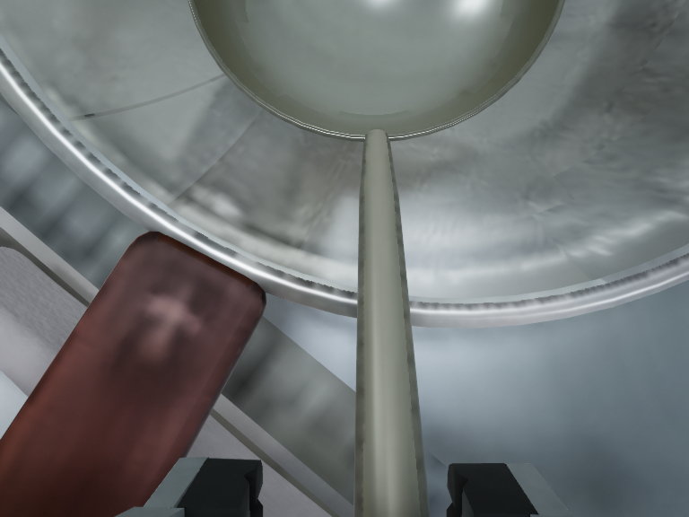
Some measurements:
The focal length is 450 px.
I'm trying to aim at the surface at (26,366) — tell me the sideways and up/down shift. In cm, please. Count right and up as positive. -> [-9.4, 1.1]
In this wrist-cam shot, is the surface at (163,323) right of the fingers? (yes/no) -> no
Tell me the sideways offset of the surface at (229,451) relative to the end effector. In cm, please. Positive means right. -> -4.4
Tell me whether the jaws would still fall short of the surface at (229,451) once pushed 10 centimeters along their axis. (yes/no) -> no
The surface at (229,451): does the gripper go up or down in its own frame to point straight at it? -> down
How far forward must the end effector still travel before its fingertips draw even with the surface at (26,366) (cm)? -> 4.2
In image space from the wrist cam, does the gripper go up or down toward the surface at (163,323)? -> up
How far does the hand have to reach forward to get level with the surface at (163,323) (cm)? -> 2.9
